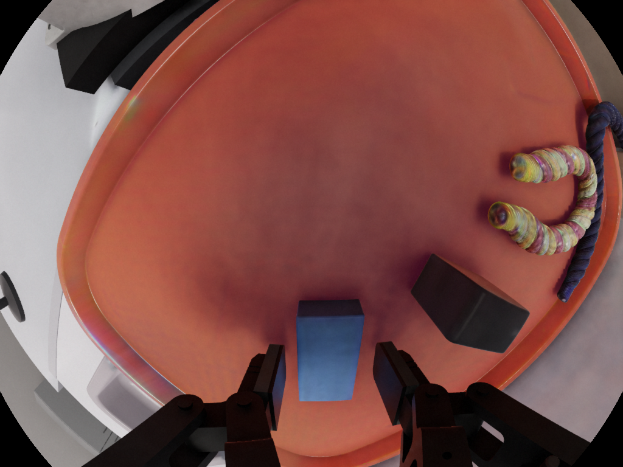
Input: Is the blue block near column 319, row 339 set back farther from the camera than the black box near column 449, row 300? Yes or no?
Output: Yes
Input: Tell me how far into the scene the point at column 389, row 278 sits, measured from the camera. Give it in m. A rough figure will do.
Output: It's roughly 0.11m from the lens.
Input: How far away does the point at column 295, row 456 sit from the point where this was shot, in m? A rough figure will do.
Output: Depth: 0.15m.
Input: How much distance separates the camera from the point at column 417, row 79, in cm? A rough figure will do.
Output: It's roughly 9cm from the lens.
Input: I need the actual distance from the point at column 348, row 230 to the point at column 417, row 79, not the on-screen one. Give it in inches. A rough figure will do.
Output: It's about 3in.
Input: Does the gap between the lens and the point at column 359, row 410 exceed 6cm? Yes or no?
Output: Yes
